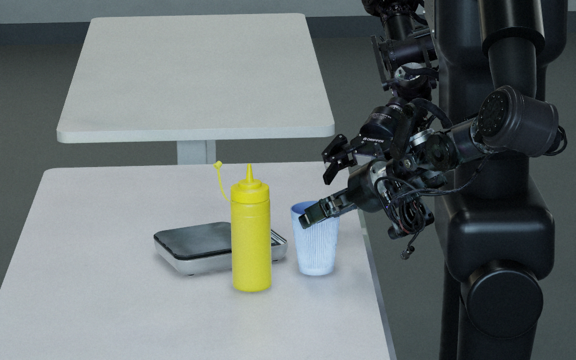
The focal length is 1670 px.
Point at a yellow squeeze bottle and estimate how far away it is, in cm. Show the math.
Position in the image: (256, 229)
Endpoints: (231, 245), (271, 244)
Apparent size = √((271 − 231)² + (245 − 244)²) = 40 px
Real size ≈ 6.2 cm
Depth = focal length × real size / apparent size = 1670 × 6.2 / 40 = 258.9 cm
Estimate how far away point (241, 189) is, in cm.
260.3
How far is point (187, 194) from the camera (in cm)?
313.3
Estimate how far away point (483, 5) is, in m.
2.381
